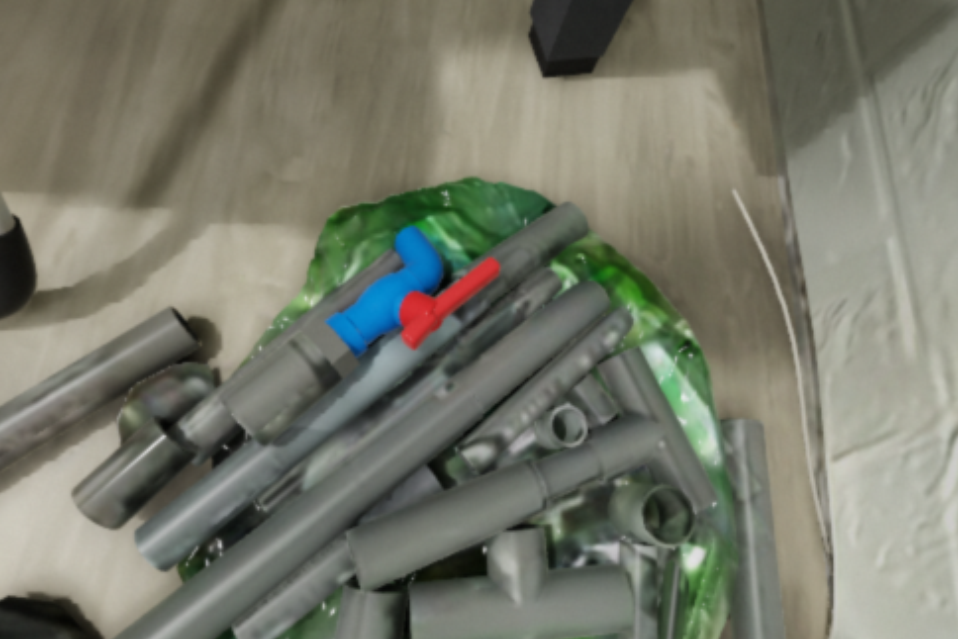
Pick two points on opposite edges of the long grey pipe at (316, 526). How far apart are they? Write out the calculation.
Physical size ~ 2.5 cm
Opposite edges: (295, 498), (329, 543)
Apparent size = sqrt((329 - 295)**2 + (543 - 498)**2) = 56 px
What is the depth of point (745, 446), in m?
0.281
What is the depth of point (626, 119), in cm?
36.8
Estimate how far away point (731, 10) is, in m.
0.421
